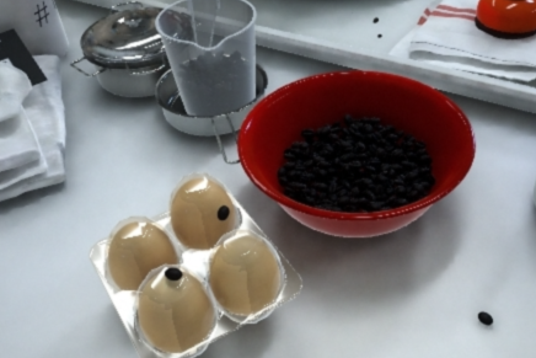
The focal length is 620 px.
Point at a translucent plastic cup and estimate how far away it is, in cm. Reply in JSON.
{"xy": [208, 59], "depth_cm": 48.0}
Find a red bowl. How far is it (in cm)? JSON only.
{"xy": [360, 99], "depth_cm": 49.4}
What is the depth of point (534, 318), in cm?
38.2
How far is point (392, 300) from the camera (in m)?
0.396
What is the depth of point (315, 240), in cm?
43.6
